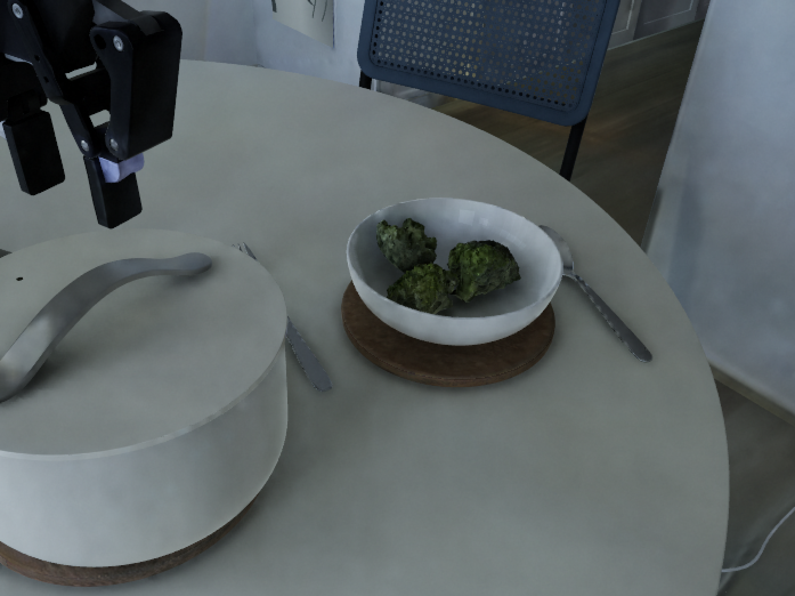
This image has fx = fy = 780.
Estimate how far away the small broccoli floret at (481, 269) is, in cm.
66.0
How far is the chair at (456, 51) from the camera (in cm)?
145.8
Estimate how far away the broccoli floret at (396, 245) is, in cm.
66.4
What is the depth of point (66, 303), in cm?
41.1
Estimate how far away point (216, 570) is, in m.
0.47
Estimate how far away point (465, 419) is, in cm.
58.0
